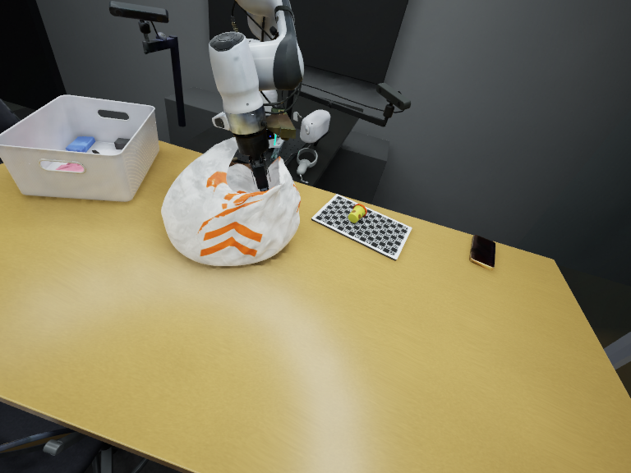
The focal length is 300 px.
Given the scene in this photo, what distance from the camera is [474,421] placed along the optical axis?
594 millimetres

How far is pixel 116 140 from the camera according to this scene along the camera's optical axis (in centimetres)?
110.5

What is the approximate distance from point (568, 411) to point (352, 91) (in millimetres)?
2319

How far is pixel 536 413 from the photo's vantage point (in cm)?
63.0

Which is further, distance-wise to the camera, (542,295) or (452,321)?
(542,295)

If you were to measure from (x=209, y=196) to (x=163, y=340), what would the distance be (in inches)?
12.57

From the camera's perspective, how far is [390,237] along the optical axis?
0.986 meters

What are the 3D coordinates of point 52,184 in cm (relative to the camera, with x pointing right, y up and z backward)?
(-71.6, 14.2, -81.4)

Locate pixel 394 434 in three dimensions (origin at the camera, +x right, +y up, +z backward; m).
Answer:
(0.145, -0.363, -0.549)

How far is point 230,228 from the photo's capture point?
2.310 feet

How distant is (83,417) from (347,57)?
2.419 meters

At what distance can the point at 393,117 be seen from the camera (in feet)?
7.922

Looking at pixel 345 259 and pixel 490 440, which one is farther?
pixel 345 259

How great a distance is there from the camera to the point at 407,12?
200.4 cm

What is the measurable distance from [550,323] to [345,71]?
2091 mm

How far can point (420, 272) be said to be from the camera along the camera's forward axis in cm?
89.7

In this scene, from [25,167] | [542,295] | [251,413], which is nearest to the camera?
[251,413]
